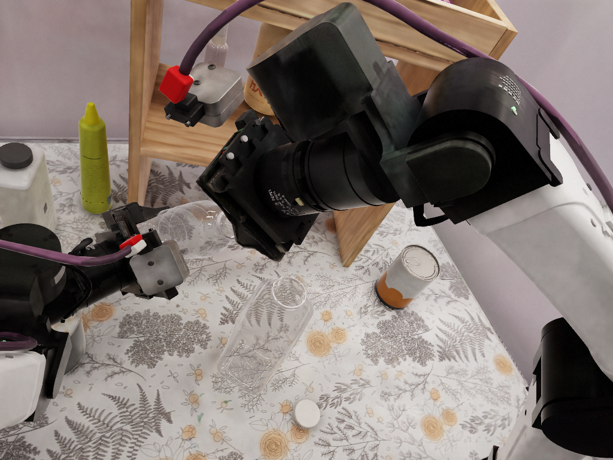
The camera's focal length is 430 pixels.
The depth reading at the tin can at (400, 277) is 74.2 centimetres.
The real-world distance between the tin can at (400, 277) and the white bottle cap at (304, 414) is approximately 27.5 centimetres.
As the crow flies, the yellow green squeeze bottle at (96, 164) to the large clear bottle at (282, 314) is 38.0 centimetres.
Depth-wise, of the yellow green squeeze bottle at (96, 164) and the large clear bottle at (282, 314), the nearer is the large clear bottle.
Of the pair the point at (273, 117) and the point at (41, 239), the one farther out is the point at (273, 117).
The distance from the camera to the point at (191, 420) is 57.9 centimetres.
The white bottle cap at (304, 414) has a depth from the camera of 61.9 centimetres.
